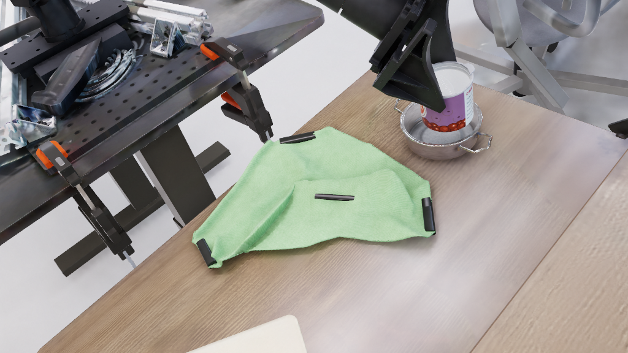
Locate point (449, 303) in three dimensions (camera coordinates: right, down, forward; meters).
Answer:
(0.134, 0.126, 0.546)

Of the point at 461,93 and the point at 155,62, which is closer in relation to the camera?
the point at 461,93

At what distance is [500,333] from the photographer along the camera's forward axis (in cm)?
38.3

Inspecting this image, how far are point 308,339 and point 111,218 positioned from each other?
1.106ft

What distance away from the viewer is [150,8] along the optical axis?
874 millimetres

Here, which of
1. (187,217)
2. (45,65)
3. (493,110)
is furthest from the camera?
(187,217)

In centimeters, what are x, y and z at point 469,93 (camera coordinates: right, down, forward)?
(17.6, -9.4, 62.3)

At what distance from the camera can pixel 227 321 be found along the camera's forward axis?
584 millimetres

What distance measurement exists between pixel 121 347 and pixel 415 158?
0.40 meters

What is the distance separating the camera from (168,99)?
769 mm

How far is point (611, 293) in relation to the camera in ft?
1.27

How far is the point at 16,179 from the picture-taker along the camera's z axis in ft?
2.35

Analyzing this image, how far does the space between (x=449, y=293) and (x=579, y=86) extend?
1230 millimetres

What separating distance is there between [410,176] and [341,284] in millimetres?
163

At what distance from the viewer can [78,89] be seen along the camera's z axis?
0.77 m

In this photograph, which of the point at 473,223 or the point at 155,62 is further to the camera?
the point at 155,62

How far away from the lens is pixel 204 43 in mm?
798
